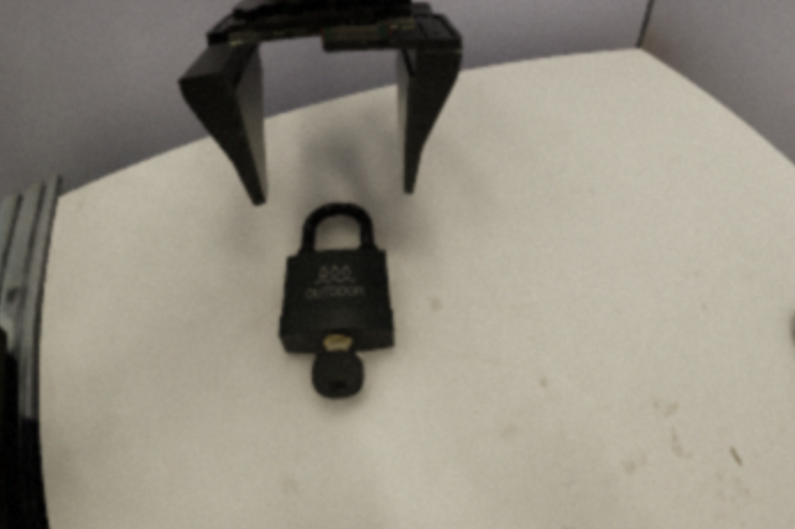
**Can you estimate how wide the black padlock at (x=331, y=292) actually is, in m? No need to be exact.**
It measures about 0.05 meters.

**open gripper how much for the key at (x=347, y=363), in m? No need to be exact.**
Approximately 0.03 meters.

**Estimate depth: the key at (x=347, y=363). [m] No need to be exact.**
Maybe 0.20 meters.

**depth from camera for the black padlock at (x=331, y=292)
[m] No need to be exact.**
0.22 meters.

**Length of the straight line joining the black padlock at (x=331, y=292) and the key at (x=347, y=363), in m? No need to be exact.**
0.04 meters

